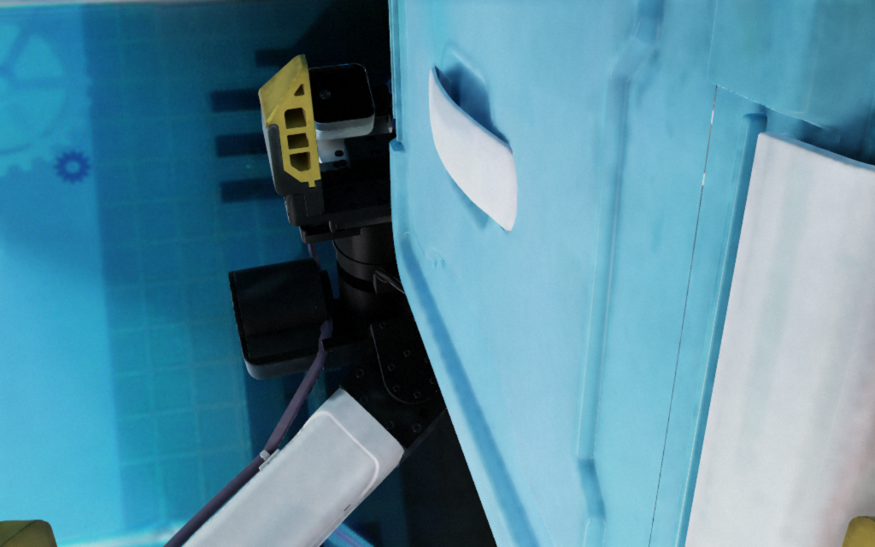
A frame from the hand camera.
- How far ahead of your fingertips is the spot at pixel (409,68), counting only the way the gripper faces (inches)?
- Approx. 10.7 in.
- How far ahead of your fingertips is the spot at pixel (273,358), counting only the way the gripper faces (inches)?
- Approx. 13.7 in.
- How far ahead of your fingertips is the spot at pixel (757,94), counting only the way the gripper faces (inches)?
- Approx. 0.8 in.
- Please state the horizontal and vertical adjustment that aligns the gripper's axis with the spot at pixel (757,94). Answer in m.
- 0.036 m right, then 0.052 m up.
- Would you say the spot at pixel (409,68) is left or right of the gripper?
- Left.
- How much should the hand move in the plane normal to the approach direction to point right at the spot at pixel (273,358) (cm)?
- 10.4 cm left, then 19.3 cm down.
